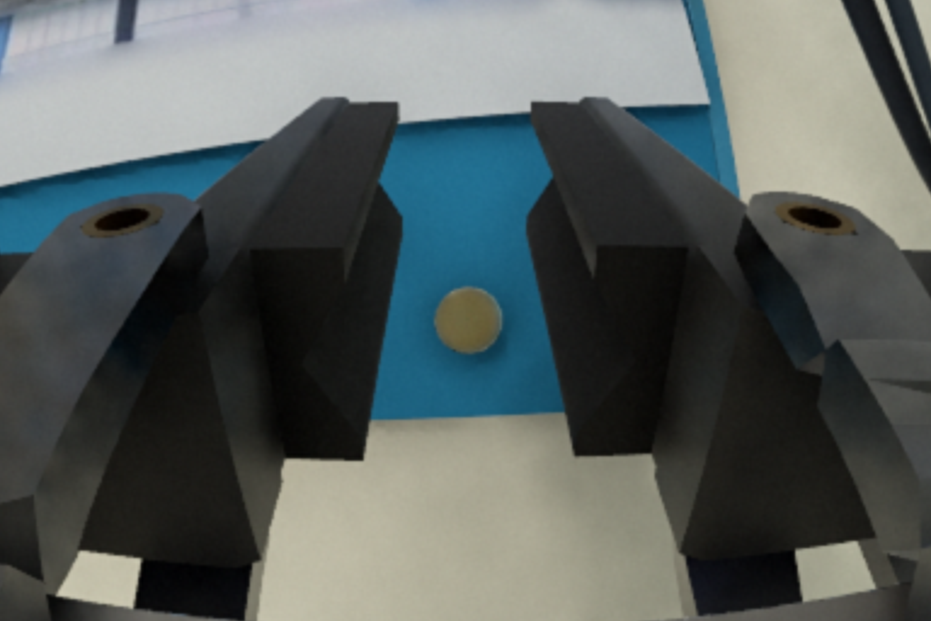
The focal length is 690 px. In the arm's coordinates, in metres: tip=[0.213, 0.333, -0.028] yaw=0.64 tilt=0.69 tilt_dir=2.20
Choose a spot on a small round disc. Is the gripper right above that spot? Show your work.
Small round disc: at (459, 321)
Spot straight below the gripper: (461, 255)
Offset right in the picture ~ -0.001 m
Offset up in the picture ~ -0.014 m
Picture right, in the arm's axes = (cos(yaw), sin(yaw)) = (cos(0.64), sin(0.64)) = (0.802, 0.597)
Picture up, in the arm's axes = (-sin(yaw), cos(yaw)) = (-0.597, 0.802)
Move = offset right * picture right + offset up * picture up = -0.001 * (0.802, 0.597) + (-0.014) * (-0.597, 0.802) = (0.008, -0.012) m
New position = tip + move = (0.213, 0.333) + (0.008, -0.012) = (0.221, 0.321) m
Distance to move = sqrt(0.008**2 + (-0.012)**2) = 0.014 m
Lined up (within 0.02 m)? 0.014 < 0.02, so yes
